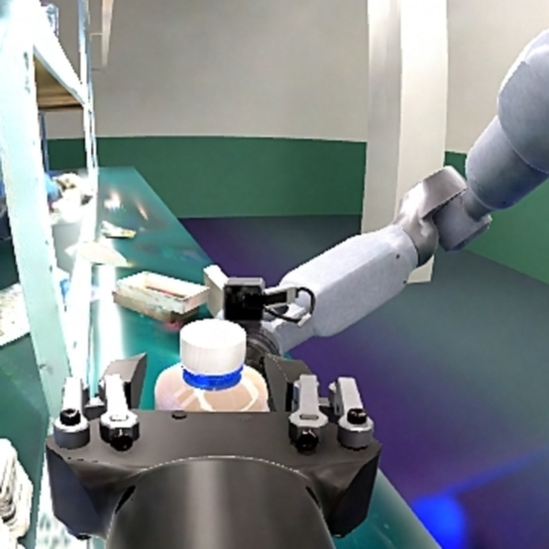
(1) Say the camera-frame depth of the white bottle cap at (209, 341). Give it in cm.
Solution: Around 24.1 centimetres.
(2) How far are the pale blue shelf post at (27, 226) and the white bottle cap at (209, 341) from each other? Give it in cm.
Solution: Around 29.2 centimetres, point to point.
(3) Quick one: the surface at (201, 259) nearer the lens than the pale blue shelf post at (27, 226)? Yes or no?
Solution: no
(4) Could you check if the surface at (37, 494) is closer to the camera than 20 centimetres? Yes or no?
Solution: no
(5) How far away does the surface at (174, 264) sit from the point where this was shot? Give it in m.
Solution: Approximately 1.169 metres.
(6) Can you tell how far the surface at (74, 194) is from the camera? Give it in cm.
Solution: Somewhere near 197.1 centimetres.
